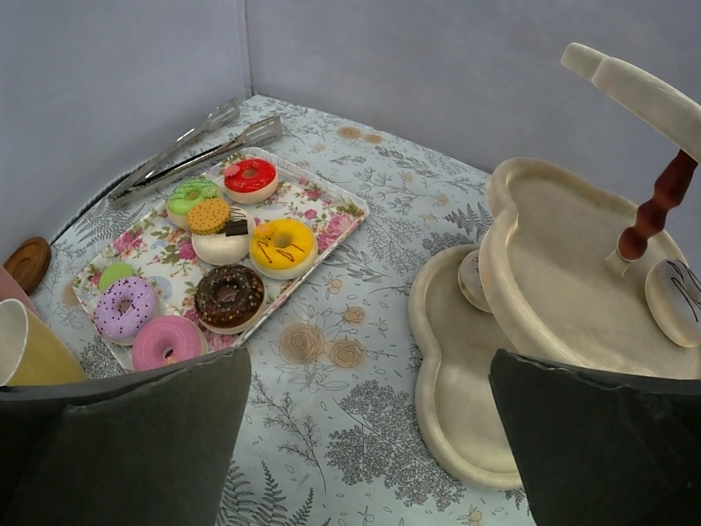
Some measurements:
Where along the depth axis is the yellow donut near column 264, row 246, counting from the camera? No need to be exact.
Looks like 30 cm.
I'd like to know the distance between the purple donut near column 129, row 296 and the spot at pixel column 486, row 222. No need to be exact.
Best guess: 41 cm.
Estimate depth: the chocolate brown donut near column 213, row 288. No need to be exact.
Around 27 cm.
